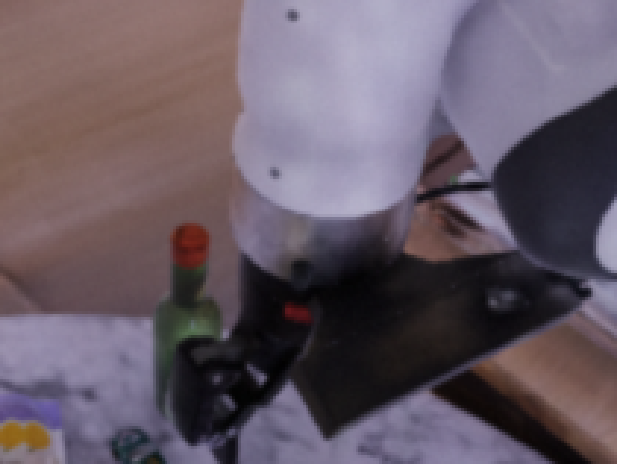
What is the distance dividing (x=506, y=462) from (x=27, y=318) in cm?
36.5

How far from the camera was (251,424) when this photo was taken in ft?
3.347

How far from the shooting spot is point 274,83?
590 millimetres

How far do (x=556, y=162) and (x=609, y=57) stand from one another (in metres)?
0.046

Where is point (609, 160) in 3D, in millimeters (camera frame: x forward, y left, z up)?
(548, -113, 27)

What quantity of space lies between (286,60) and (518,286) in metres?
0.175

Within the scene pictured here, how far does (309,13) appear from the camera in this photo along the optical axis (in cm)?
56.0

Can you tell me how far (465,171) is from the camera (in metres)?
1.085

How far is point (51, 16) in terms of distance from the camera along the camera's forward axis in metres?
2.432

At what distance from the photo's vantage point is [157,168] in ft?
7.256

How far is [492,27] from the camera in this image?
0.599m

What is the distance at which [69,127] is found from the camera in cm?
225.7

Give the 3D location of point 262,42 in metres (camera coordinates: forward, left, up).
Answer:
(0.584, 0.019, 0.077)

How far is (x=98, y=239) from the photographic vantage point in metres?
2.107

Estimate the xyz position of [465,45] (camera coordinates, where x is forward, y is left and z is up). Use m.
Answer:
(0.608, -0.066, 0.079)
